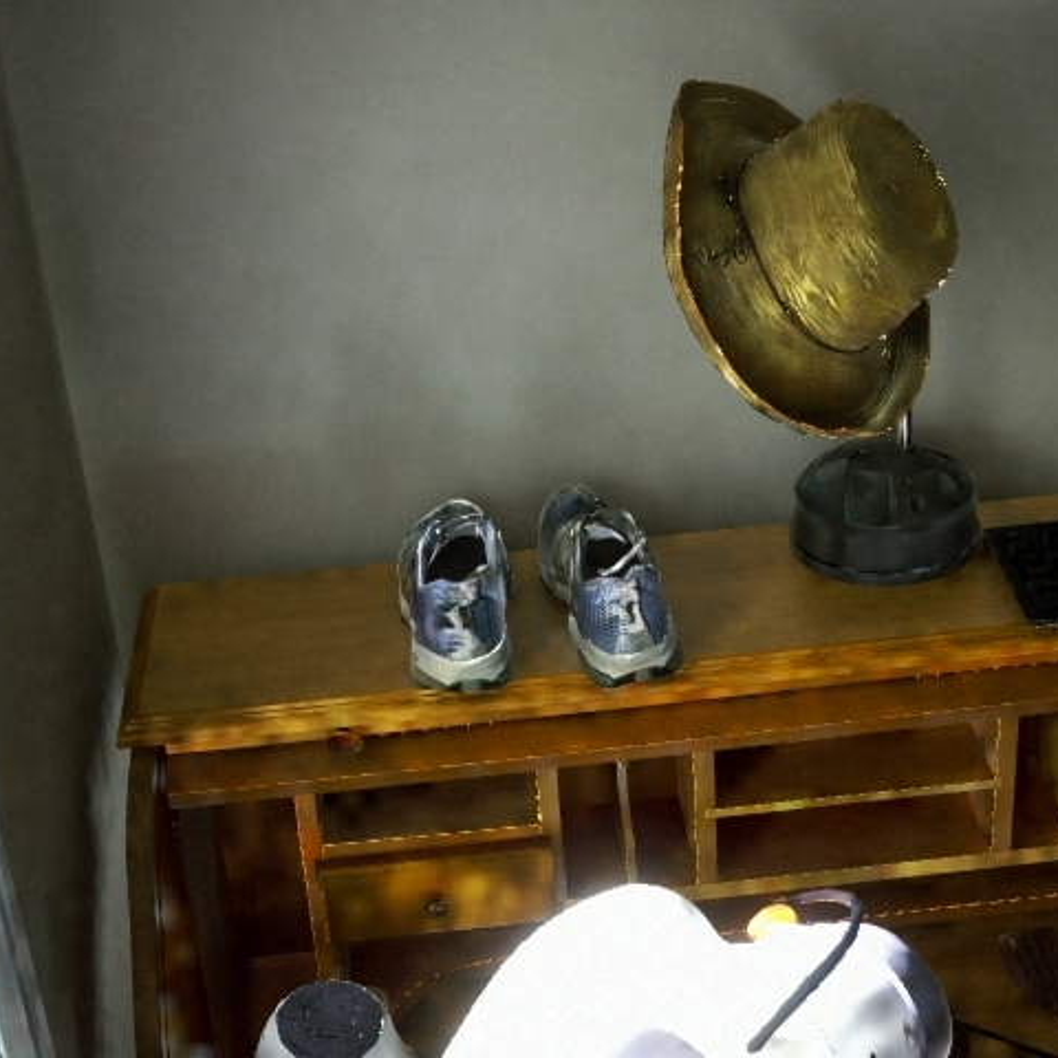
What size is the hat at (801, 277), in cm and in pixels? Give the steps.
Physical span: about 23.6 cm
Edges: (782, 424), (823, 108)
Apparent span = sqrt((823 - 782)^2 + (424 - 108)^2) = 319 px
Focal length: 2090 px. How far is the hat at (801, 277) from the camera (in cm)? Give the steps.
Depth = focal length * physical span / apparent span = 2090 * 23.6 / 319 = 154.6 cm
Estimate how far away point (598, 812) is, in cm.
200.0
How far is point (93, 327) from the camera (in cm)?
182.3
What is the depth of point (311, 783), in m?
1.723
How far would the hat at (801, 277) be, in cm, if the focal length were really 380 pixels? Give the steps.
Depth = focal length * physical span / apparent span = 380 * 23.6 / 319 = 28.1 cm
